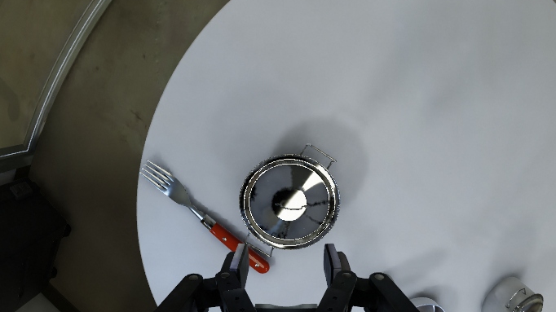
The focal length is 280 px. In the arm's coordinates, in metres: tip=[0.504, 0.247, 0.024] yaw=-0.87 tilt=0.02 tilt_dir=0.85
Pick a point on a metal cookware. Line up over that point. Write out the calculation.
Metal cookware: pixel (275, 189)
Where the gripper would land: (286, 214)
Offset right in the picture ≈ -0.011 m
Offset up in the picture ≈ 0.027 m
Picture right, in the arm's axes = (cos(yaw), sin(yaw)) = (cos(-0.87), sin(-0.87)) = (0.645, -0.764)
Picture up, in the arm's axes = (-sin(yaw), cos(yaw)) = (0.764, 0.645)
Move = offset right × picture right + offset up × picture up = -0.011 × (0.645, -0.764) + 0.027 × (0.764, 0.645) = (0.014, 0.026) m
Target = tip + move = (0.504, 0.247) + (0.014, 0.026) = (0.518, 0.273) m
Length of the move = √(0.014² + 0.026²) = 0.030 m
Lined up before the move (within 0.02 m)? 0.030 ≥ 0.02, so no
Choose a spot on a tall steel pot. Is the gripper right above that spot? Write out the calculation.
Tall steel pot: pixel (505, 295)
Where the gripper would land: (286, 214)
Offset right in the picture ≈ 0.340 m
Offset up in the picture ≈ -0.155 m
Picture right, in the arm's axes = (cos(yaw), sin(yaw)) = (cos(-0.87), sin(-0.87)) = (0.645, -0.764)
Picture up, in the arm's axes = (-sin(yaw), cos(yaw)) = (0.764, 0.645)
Move = offset right × picture right + offset up × picture up = 0.340 × (0.645, -0.764) + (-0.155) × (0.764, 0.645) = (0.101, -0.360) m
Target = tip + move = (0.504, 0.247) + (0.101, -0.360) = (0.605, -0.113) m
Length of the move = √(0.101² + (-0.360)²) = 0.374 m
Lined up (within 0.02 m)? 0.374 ≥ 0.02, so no
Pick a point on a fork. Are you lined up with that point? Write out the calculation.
Fork: pixel (216, 229)
Where the gripper would land: (286, 214)
Offset right in the picture ≈ -0.081 m
Offset up in the picture ≈ -0.030 m
Picture right, in the arm's axes = (cos(yaw), sin(yaw)) = (cos(-0.87), sin(-0.87)) = (0.645, -0.764)
Picture up, in the arm's axes = (-sin(yaw), cos(yaw)) = (0.764, 0.645)
Move = offset right × picture right + offset up × picture up = -0.081 × (0.645, -0.764) + (-0.030) × (0.764, 0.645) = (-0.075, 0.043) m
Target = tip + move = (0.504, 0.247) + (-0.075, 0.043) = (0.429, 0.290) m
Length of the move = √((-0.075)² + 0.043²) = 0.086 m
Lined up (within 0.02 m)? 0.086 ≥ 0.02, so no
